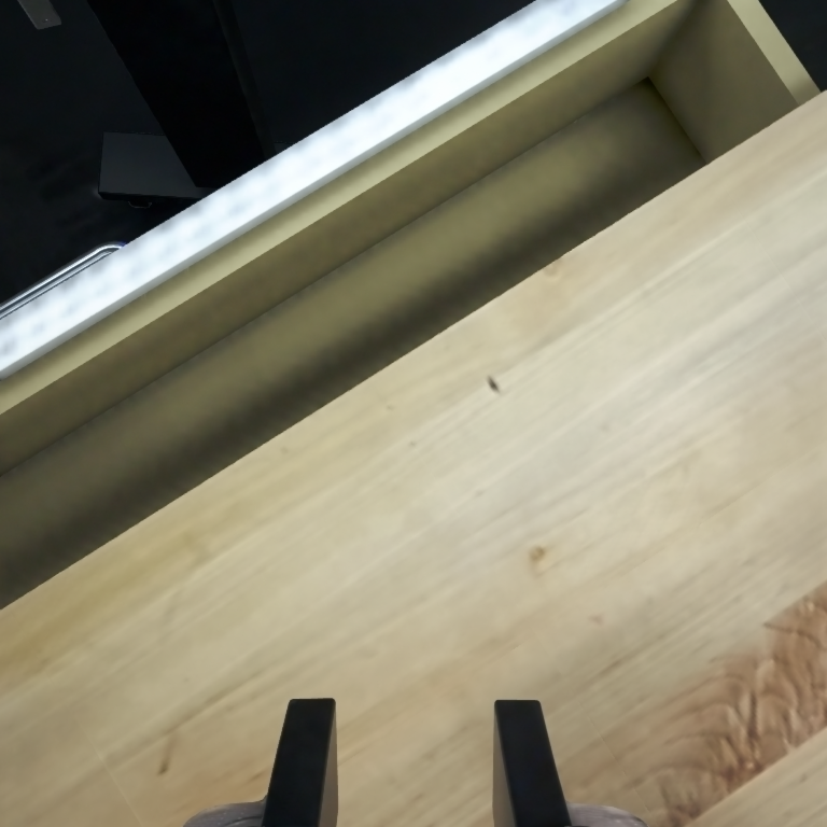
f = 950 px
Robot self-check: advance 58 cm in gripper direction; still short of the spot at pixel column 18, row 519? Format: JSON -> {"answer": false}
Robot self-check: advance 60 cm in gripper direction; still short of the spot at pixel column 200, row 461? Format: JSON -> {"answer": false}
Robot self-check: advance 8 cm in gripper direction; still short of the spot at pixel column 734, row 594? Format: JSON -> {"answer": true}
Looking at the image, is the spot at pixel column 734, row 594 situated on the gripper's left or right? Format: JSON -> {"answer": "right"}
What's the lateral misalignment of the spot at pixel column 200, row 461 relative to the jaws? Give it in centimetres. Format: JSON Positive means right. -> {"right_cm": -11.2}
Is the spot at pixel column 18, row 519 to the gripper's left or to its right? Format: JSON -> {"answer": "left"}
